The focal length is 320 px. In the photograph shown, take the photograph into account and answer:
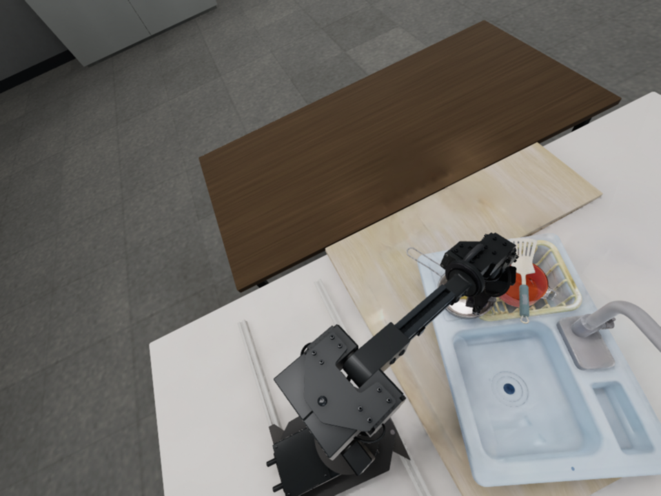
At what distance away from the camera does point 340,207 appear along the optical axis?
93.1 centimetres

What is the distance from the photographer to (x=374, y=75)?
1205 mm

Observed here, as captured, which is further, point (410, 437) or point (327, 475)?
point (410, 437)

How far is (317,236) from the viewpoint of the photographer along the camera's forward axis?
2.947ft

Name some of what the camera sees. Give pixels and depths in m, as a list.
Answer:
- yellow drying rack (566, 271): 0.590 m
- spatula (524, 262): 0.615 m
- blue toy sink (583, 423): 0.512 m

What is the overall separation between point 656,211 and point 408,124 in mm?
653

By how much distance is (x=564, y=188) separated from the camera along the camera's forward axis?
0.776 m

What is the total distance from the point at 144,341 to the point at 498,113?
6.136 feet

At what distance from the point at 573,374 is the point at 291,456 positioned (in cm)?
49.3

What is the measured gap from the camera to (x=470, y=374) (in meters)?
0.602

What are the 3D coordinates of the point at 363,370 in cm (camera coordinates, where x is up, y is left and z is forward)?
(-11.8, -3.2, 31.2)

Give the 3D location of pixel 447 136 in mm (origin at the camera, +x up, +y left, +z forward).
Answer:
(338, -353, 977)

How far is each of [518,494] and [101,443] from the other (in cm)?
171.6

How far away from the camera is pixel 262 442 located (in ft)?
2.148

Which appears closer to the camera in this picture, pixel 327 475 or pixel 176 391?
pixel 327 475

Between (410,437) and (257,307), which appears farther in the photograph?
(257,307)

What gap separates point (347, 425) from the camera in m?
0.283

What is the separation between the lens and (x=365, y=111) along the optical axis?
1115 millimetres
